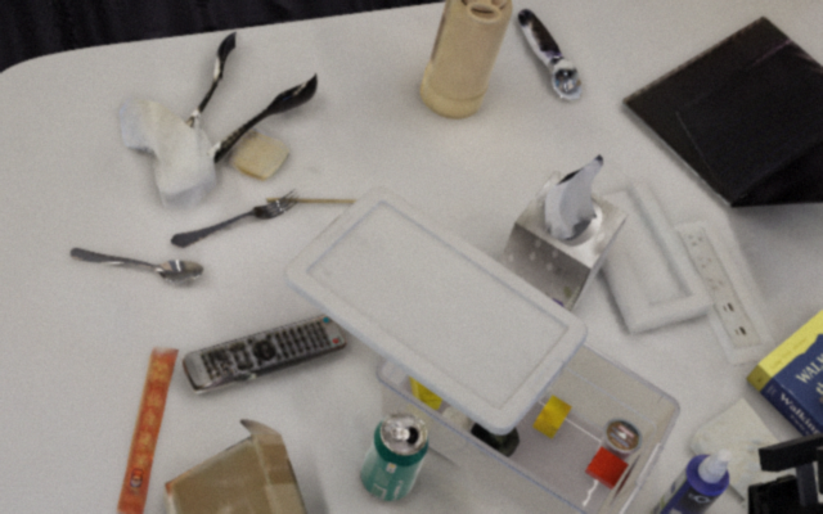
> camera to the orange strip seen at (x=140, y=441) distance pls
1.59 m.
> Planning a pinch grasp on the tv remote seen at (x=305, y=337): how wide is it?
0.05 m.
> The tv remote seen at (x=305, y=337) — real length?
0.21 m.
